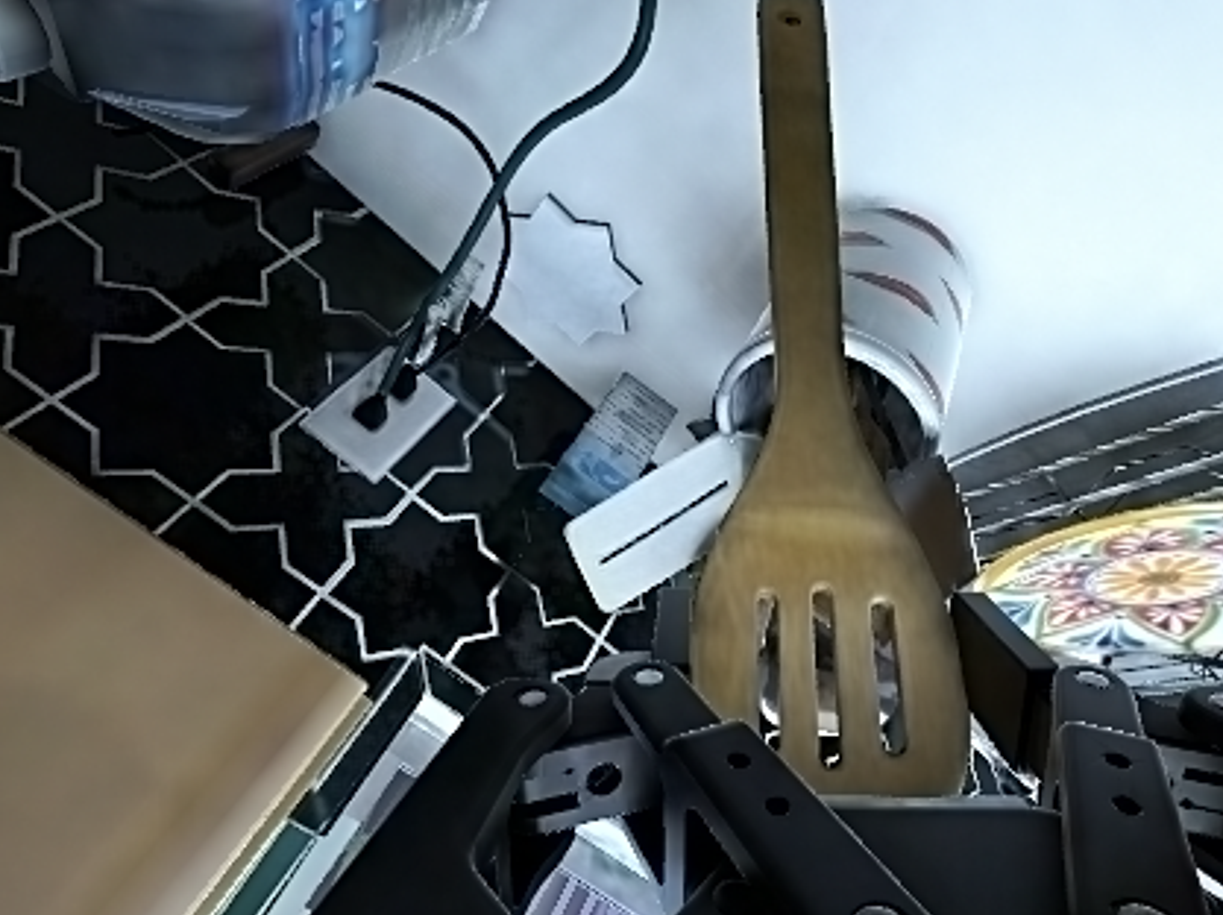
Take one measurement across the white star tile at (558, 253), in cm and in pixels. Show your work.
Physical size ≈ 11.9 cm
Endpoints: (535, 211), (601, 330)
Size in pixels = √((601 − 535)² + (330 − 211)²) = 136 px
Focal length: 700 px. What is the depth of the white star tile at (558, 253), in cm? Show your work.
Distance = focal length × physical size / size in pixels = 700 × 11.9 / 136 = 61.2 cm
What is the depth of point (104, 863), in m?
0.188
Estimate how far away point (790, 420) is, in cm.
18.1
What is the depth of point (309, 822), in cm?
47.1
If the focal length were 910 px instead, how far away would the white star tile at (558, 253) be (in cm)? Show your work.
Distance = focal length × physical size / size in pixels = 910 × 11.9 / 136 = 79.6 cm
